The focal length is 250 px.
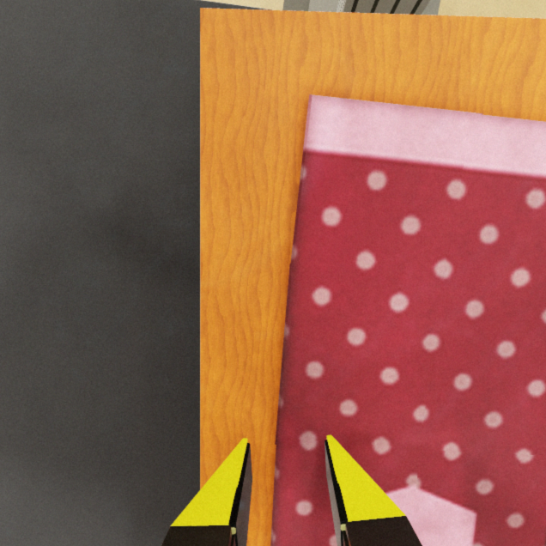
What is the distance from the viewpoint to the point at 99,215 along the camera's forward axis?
195 millimetres

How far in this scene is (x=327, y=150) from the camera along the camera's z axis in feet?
0.342

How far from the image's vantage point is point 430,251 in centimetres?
10.9

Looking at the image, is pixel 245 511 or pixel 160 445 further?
pixel 160 445

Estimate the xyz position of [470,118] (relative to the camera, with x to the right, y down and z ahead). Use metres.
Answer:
(0.086, -0.068, 0.099)

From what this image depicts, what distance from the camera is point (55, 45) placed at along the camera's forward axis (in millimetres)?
176

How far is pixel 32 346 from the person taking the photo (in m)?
0.216

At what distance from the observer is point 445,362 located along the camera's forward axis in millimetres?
118

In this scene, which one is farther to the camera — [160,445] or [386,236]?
[160,445]

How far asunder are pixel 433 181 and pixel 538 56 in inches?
2.83

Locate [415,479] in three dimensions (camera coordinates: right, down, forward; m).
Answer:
(0.071, 0.102, 0.128)

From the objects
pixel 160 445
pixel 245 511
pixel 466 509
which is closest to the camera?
pixel 245 511

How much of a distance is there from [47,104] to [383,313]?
0.893 ft

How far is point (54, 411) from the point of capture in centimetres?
22.5

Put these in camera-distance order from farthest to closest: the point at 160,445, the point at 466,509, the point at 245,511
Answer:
the point at 160,445, the point at 466,509, the point at 245,511

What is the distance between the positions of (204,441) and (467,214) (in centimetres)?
16.9

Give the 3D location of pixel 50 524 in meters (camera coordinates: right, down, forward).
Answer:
(-0.194, 0.219, 0.243)

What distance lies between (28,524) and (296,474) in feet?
0.916

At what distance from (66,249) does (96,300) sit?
4.6 cm

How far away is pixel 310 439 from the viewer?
12.8 cm

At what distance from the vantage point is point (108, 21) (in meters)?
0.171

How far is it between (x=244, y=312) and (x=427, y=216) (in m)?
0.096
